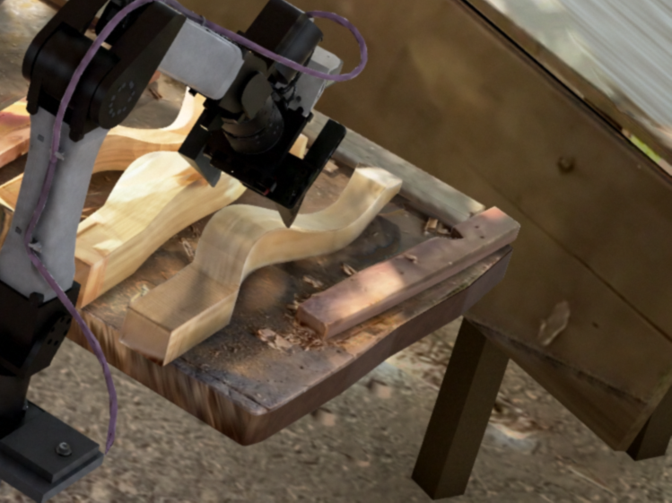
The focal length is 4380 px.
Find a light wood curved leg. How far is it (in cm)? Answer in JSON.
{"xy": [198, 284], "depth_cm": 428.8}
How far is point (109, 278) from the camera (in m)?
4.315
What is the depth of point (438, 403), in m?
5.469
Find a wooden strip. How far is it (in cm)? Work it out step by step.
Location: (449, 261)
Edge pixels: (397, 253), (417, 293)
Apparent size = sqrt((417 - 397)^2 + (293 - 253)^2) = 45 px
Physical size ≈ 4.8 cm
Depth = focal length * physical size / apparent size = 4380 * 4.8 / 45 = 467.2 cm
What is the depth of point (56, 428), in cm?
407.7
